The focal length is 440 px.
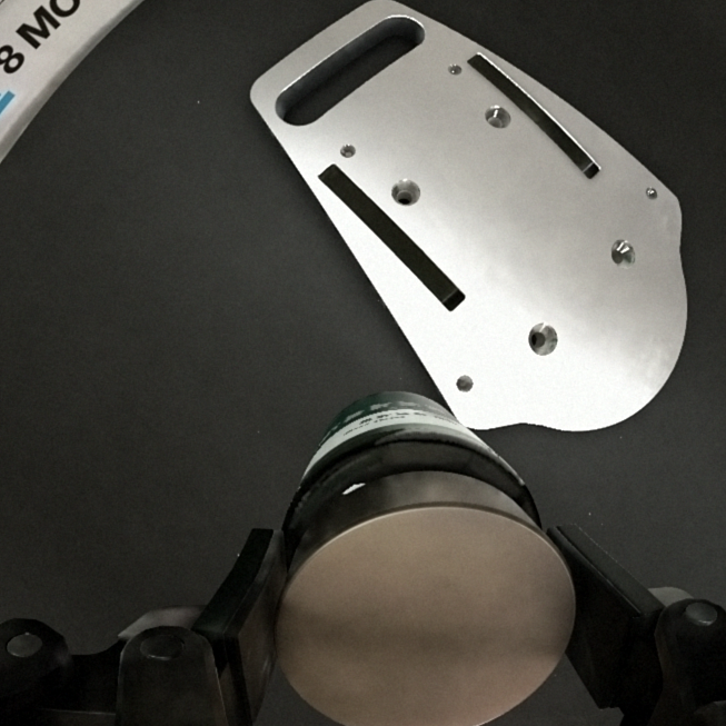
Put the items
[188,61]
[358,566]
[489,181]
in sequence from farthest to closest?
1. [188,61]
2. [489,181]
3. [358,566]

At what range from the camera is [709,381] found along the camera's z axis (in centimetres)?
22.9

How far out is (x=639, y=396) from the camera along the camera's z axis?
210 mm

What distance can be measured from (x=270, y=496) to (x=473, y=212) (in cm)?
18.8

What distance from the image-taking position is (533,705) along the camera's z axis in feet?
0.788

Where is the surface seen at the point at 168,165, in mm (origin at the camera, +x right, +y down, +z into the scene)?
(-119, -122, 236)

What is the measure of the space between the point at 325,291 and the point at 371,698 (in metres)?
0.199

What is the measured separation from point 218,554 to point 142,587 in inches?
2.73

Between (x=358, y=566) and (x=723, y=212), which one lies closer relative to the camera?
(x=358, y=566)

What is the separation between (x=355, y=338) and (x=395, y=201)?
7.5cm

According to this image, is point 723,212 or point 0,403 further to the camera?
point 0,403

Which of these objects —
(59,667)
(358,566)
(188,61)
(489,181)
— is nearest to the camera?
(59,667)

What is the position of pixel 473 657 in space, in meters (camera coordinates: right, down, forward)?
(0.019, 0.052, 0.064)

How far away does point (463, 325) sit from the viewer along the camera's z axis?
21.2 cm

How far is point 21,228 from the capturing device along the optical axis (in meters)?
0.241

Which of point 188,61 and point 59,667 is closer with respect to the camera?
point 59,667

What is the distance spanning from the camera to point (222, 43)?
0.760ft

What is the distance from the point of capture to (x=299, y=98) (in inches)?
9.01

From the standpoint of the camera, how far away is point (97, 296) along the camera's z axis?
24.0cm

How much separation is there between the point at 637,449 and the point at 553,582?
217 mm

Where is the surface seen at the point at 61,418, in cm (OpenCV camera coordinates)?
(-19.9, 3.5, 24.4)

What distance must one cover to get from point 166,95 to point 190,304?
0.478 feet

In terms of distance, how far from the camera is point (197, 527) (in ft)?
0.796
